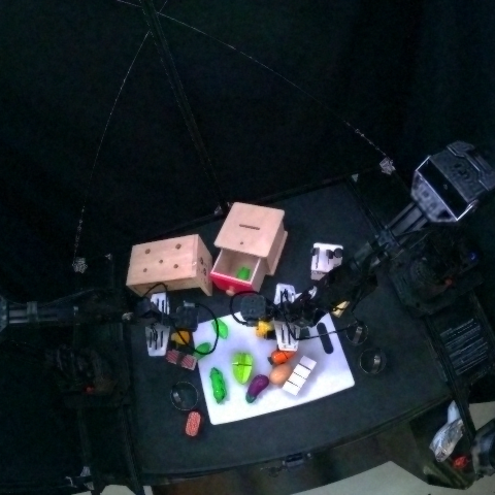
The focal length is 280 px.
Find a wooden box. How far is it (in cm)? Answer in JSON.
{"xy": [257, 232], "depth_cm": 71.9}
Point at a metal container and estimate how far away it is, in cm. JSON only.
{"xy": [195, 406], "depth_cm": 58.6}
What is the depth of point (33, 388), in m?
0.507
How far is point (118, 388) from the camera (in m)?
0.617
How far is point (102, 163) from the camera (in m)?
0.622
